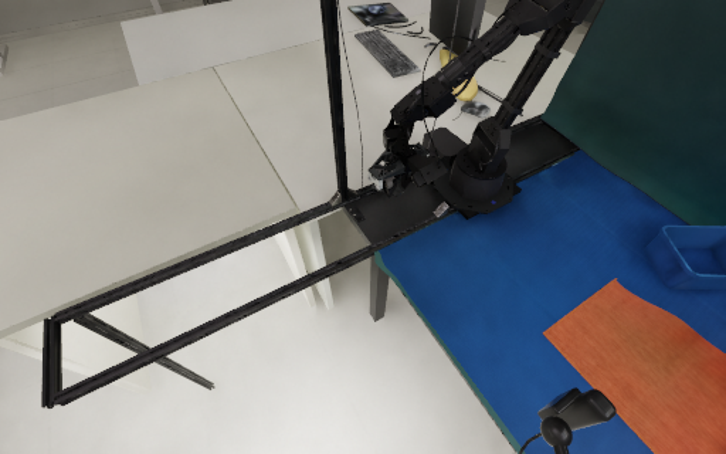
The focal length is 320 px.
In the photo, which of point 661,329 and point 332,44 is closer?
point 332,44

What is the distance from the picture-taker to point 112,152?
1012 millimetres

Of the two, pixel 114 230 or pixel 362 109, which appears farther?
pixel 362 109

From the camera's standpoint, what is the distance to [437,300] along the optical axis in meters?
0.682

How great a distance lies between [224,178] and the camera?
37.01 inches

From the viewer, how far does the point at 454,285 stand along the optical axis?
70.0 cm

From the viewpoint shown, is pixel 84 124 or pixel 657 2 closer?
pixel 657 2

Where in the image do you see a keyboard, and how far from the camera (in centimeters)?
[396,61], 131.9 centimeters

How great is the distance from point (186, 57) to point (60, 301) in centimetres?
113.3

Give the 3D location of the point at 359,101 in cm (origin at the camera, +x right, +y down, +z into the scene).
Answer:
(-1.3, -46.2, 117.7)

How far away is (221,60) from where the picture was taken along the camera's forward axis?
54.01 inches

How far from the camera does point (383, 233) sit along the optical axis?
79.4 centimetres

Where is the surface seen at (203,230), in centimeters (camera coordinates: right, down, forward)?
(-41.1, 0.9, 82.5)

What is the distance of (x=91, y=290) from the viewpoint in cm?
72.5

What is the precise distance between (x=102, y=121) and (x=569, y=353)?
4.990ft

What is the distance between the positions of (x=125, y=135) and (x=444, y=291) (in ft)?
3.695

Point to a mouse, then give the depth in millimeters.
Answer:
(470, 108), 1106 millimeters

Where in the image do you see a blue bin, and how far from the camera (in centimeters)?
(701, 237), 72.2 centimeters

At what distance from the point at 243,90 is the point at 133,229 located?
0.678 m

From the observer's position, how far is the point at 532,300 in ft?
2.240
